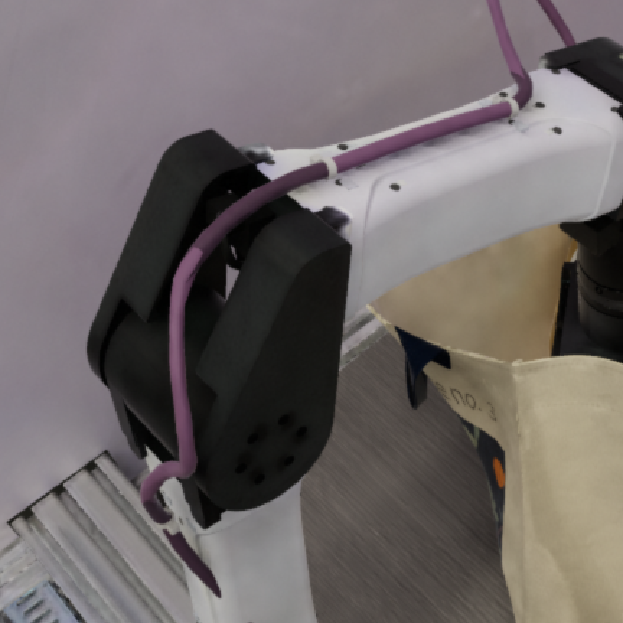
How far into the scene is the spot at pixel [224, 369], counting from the camera?
484 millimeters
Measure the spot at pixel [499, 149] to the spot at pixel [367, 587], straight line.
442 millimeters
From the camera, how far is the spot at pixel [361, 443]?
967 millimeters
The spot at pixel [224, 369] to the spot at pixel [303, 221], how far?
64 millimeters
distance from camera to the spot at pixel [499, 149]?
539 millimeters
